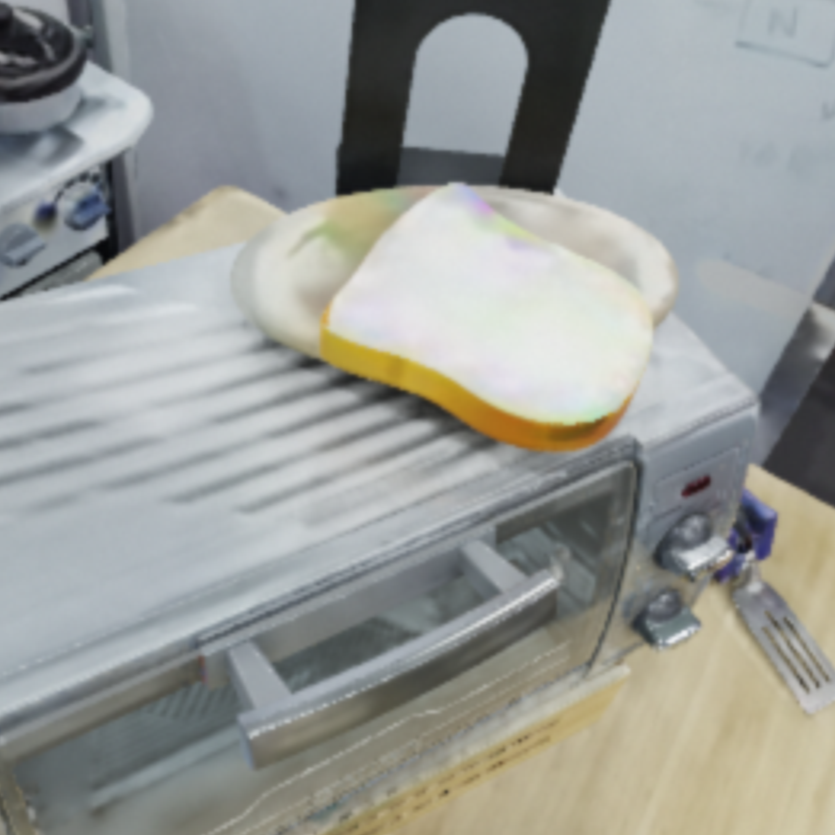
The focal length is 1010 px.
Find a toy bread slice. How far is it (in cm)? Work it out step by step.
Location: (583, 350)
Endpoints: (365, 256), (626, 408)
Apparent size = sqrt((626 - 365)^2 + (408 - 256)^2) = 302 px
Actual size ≈ 13.5 cm
Depth = focal length * actual size / apparent size = 1010 * 13.5 / 302 = 45.1 cm
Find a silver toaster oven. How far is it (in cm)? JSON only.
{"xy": [203, 641], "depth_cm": 36.9}
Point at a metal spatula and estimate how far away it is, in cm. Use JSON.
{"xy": [750, 596], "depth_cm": 71.4}
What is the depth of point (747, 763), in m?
0.64
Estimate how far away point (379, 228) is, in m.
0.51
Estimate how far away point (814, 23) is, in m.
1.05
